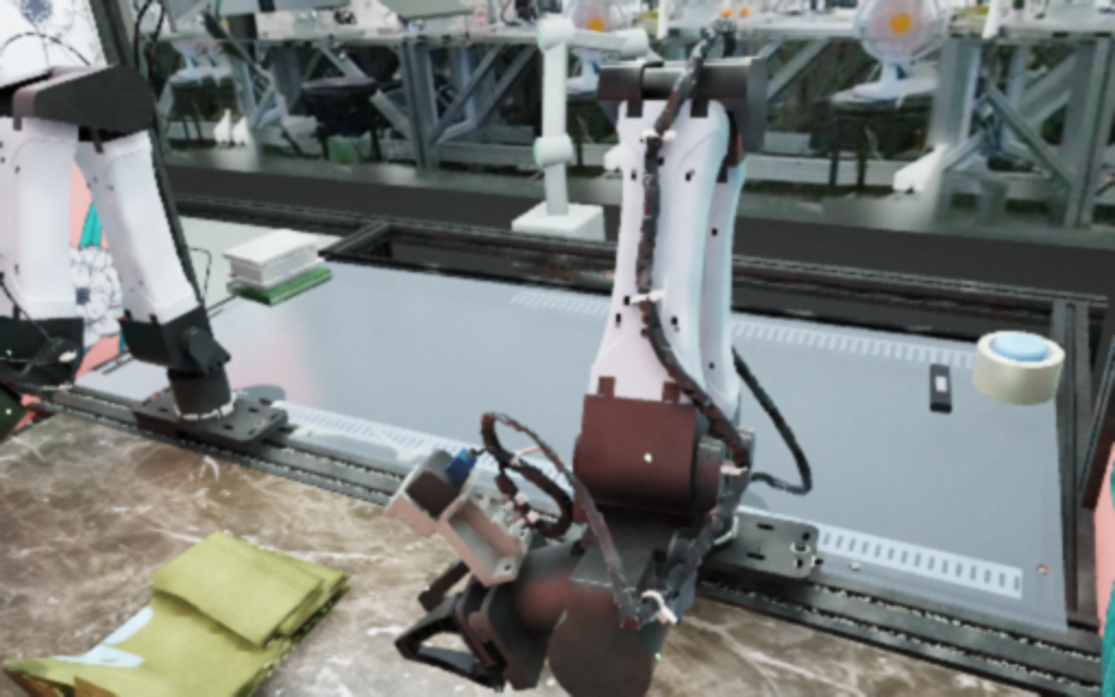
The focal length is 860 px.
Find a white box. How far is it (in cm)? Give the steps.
Location: (312, 260)
Endpoints: (233, 279), (322, 262)
Apparent size = sqrt((322 - 233)^2 + (279 - 262)^2) = 91 px
Physical size ≈ 14.0 cm
Distance from the camera = focal length * physical size / apparent size = 860 * 14.0 / 91 = 132.3 cm
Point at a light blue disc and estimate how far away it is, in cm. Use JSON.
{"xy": [1031, 351], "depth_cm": 93.5}
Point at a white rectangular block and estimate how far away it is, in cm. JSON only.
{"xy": [277, 240], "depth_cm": 140.4}
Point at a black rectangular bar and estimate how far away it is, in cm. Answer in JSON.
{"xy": [939, 393], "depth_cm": 95.6}
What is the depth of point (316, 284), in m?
1.413
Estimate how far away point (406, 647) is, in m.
0.585
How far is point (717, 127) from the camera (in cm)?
50.8
